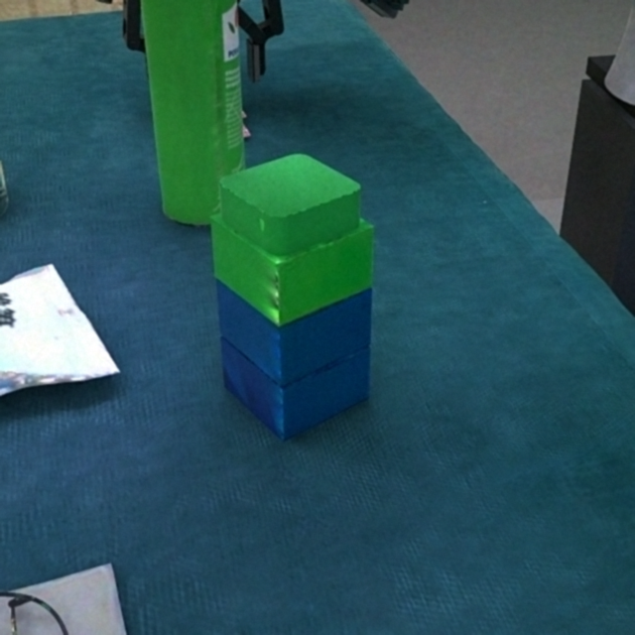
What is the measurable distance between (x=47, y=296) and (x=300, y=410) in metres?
0.192

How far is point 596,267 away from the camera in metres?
1.027

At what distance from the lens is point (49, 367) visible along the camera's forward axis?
1.882 feet

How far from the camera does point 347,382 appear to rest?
1.859 ft

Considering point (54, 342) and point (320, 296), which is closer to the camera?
point (320, 296)

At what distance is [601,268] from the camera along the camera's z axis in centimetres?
101.5

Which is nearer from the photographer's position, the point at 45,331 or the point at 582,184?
the point at 45,331

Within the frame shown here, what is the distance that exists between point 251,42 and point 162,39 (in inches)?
10.52

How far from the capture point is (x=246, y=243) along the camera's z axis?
508 millimetres

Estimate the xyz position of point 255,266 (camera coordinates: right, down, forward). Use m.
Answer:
(-0.032, -0.026, 0.509)

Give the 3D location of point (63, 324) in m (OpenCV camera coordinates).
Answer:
(-0.157, 0.005, 0.611)

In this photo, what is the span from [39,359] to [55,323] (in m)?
0.037

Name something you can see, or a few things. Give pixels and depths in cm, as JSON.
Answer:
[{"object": "white snack bag", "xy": [27, 314], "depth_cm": 60.2}]

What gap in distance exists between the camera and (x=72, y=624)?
1.472ft

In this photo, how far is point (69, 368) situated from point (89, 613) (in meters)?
0.167

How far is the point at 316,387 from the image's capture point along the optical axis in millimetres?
551

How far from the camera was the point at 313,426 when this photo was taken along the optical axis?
0.566m

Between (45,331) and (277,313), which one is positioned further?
(45,331)
